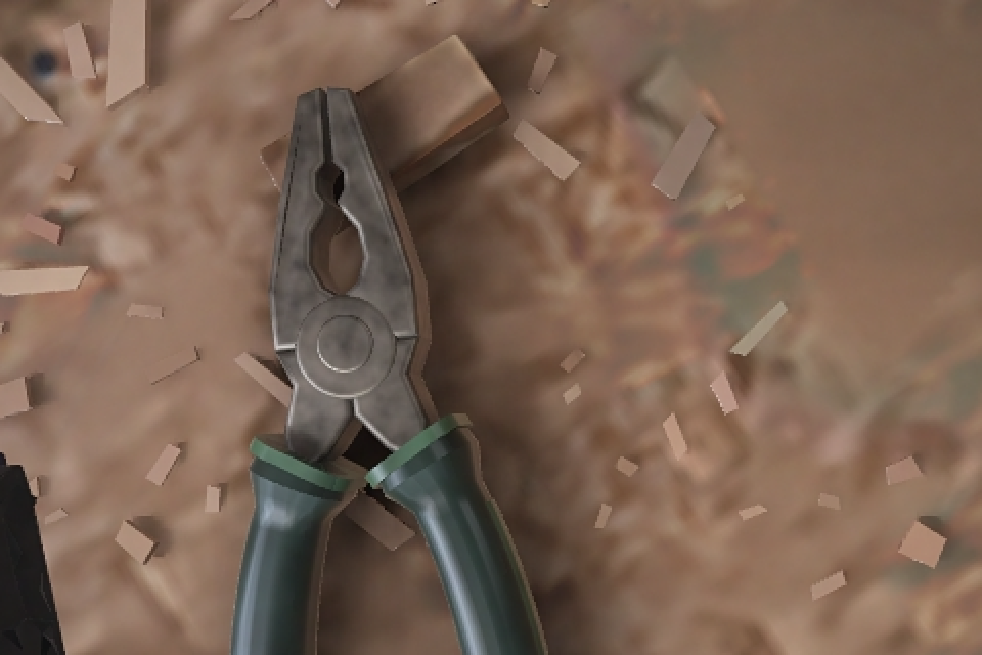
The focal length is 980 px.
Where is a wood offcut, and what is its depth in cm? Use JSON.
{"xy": [414, 144], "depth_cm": 17.2}
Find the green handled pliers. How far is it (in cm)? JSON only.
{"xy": [352, 336], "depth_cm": 16.2}
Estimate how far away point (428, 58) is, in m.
0.172
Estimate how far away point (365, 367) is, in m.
0.162
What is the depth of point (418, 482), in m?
0.158
